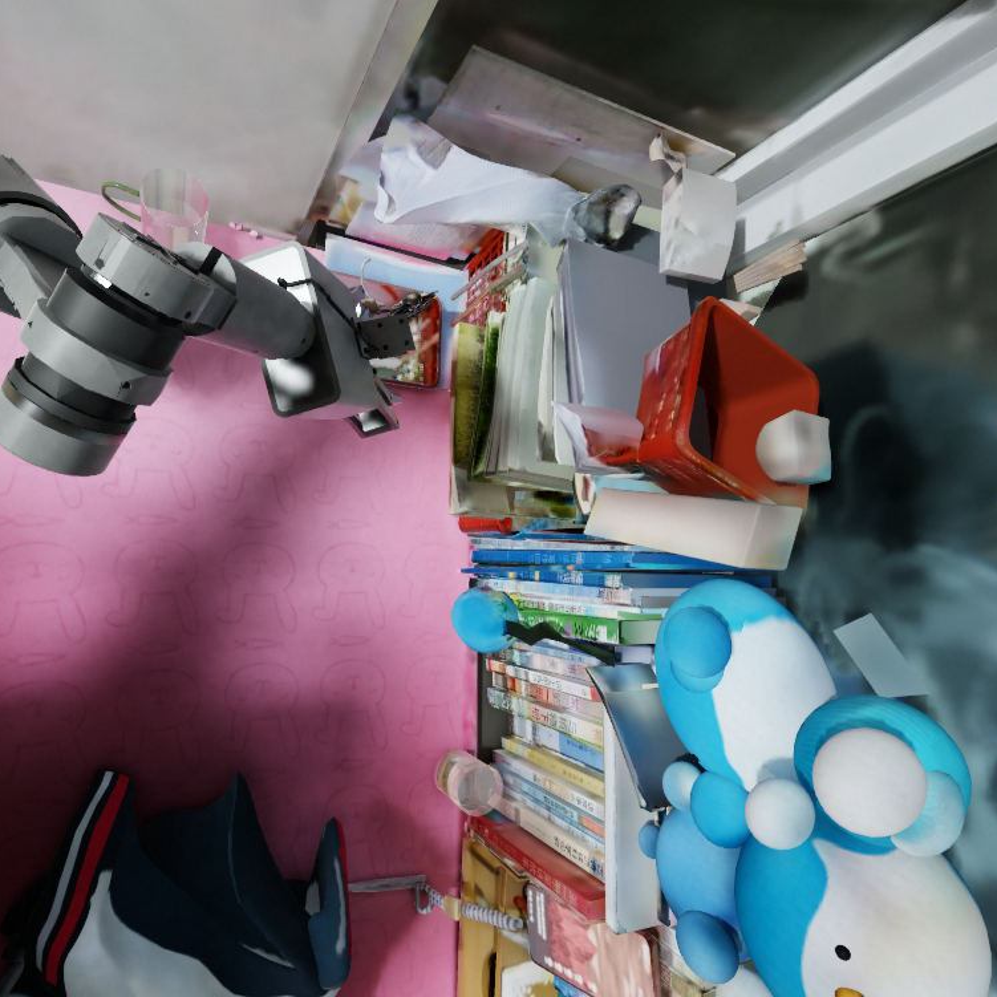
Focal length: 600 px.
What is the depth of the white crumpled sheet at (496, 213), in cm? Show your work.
Real size ≈ 19.6 cm
Edges: (381, 161), (560, 242)
Size in pixels = √((560 − 381)² + (242 − 161)²) = 196 px
Depth = focal length × real size ÷ size in pixels = 600 × 19.6 ÷ 196 = 60.0 cm
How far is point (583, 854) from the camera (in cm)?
57.8
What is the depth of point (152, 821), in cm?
57.1
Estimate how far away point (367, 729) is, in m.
0.676
